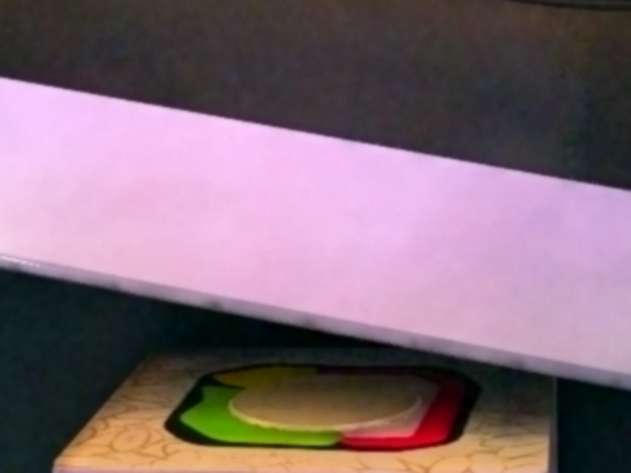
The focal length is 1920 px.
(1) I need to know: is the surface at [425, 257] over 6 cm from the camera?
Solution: yes
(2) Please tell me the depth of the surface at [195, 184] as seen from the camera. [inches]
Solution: 5.6 in
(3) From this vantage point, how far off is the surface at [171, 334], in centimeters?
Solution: 18.0 cm
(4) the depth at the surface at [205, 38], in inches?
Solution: 5.5 in
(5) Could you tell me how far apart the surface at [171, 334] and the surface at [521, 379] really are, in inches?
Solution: 1.4 in
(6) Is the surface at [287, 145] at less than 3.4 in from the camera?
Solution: no
